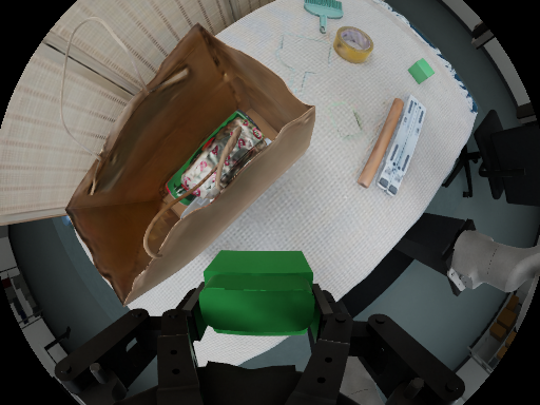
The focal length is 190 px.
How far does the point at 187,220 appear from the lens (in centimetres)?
15.4

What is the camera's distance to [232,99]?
1.001ft

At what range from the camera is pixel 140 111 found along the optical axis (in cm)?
16.6

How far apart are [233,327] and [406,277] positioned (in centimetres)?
156.0

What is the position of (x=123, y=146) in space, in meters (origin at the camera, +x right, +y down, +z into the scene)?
(-0.176, -0.068, 0.179)

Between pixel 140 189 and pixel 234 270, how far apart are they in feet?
0.963

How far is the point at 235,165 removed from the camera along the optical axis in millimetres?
304

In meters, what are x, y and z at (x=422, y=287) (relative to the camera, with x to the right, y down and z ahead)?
(1.248, 0.695, 1.122)

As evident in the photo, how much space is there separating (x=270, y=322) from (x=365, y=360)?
0.171 feet

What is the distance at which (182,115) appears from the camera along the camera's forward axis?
24.0 cm

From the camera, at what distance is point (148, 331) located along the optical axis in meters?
0.062

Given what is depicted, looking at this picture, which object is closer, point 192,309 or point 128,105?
point 192,309

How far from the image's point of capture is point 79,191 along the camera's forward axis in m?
0.159

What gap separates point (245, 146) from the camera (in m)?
0.305

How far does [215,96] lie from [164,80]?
118 mm

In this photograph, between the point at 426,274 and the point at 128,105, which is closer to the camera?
the point at 128,105
